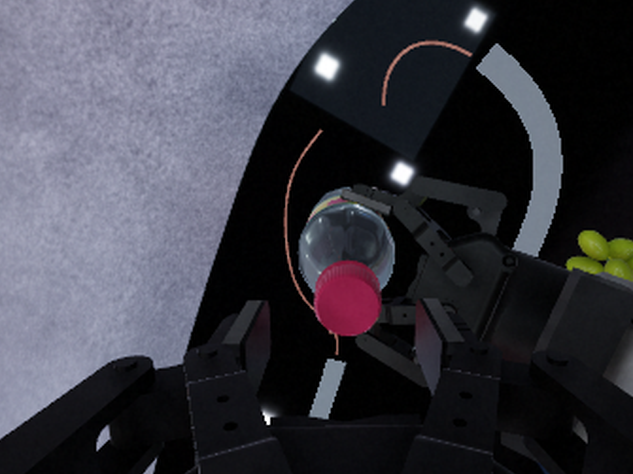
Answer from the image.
Q1. Report the depth value at the bottle @ [331, 229]. Reply in plain English.
A1. 24.1 cm.

Q2. Need depth of the point at [112, 121] from the camera. Reply in plain English.
A2. Roughly 78.8 cm.

Q3. How far does the bottle @ [331, 229] sit from the point at [4, 36]? Reply in plain English.
A3. Looks like 81.0 cm.

Q4. In terms of distance from the camera, by what margin does the point at [4, 36] exceed the point at [433, 346]? Reply in plain English.
A4. 64.6 cm, approximately.

Q5. Work out how far the point at [46, 244] is from the point at [433, 346]. Reply in plain English.
A5. About 89.4 cm.

Q6. What's the distance from my viewpoint to the point at [46, 244]? Reply in plain English.
A6. 84.3 cm.

Q7. What depth would a depth sensor at the camera report for the point at [161, 316]? Reply in plain English.
A7. It's about 86.1 cm away.

